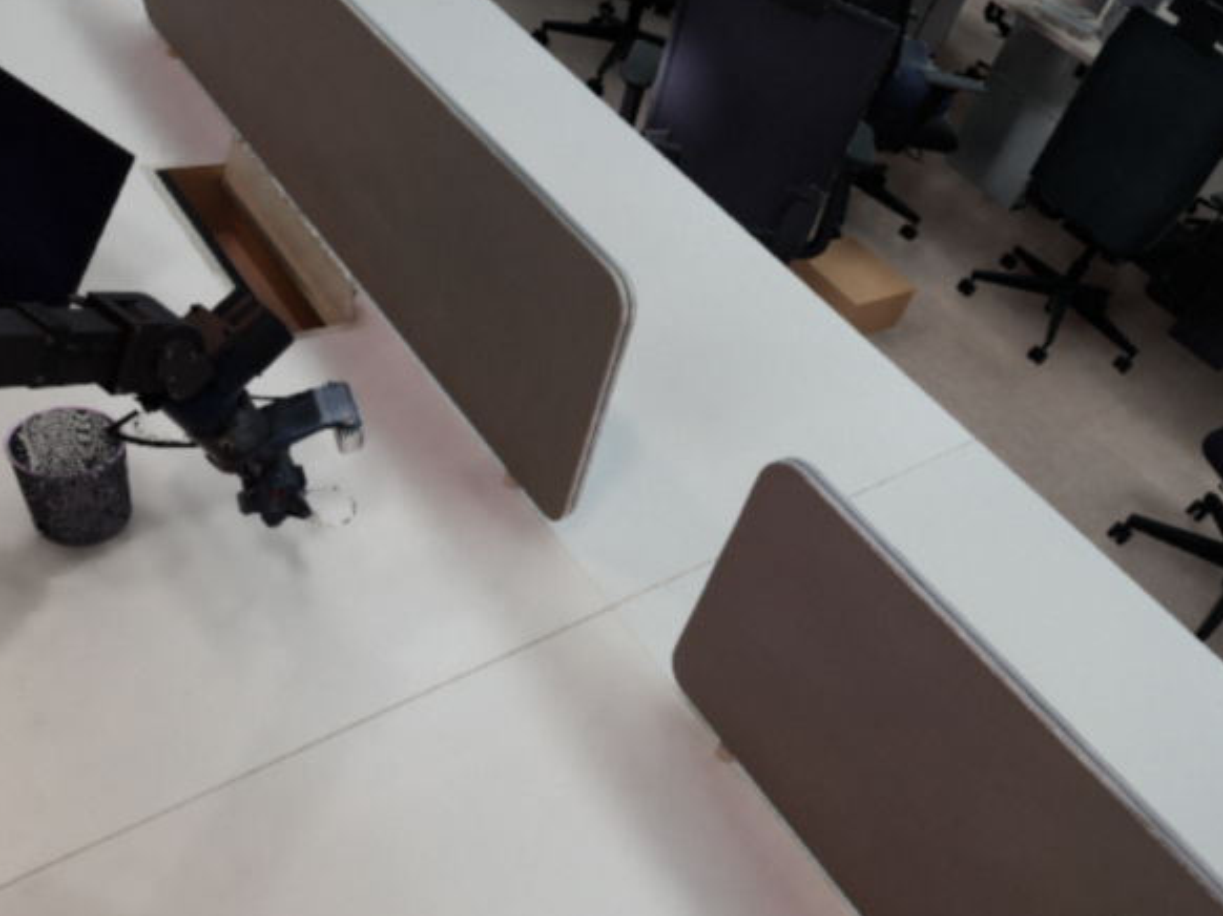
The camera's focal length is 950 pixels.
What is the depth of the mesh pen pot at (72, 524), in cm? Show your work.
True size: about 12.8 cm
Opposite edges: (49, 407), (102, 541)
Size in the image = sqrt((102 - 49)^2 + (541 - 407)^2) = 144 px
Depth = focal length * true size / size in the image = 950 * 12.8 / 144 = 84.4 cm
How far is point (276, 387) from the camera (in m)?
1.084
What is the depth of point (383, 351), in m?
1.178
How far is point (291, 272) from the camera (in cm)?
126.2
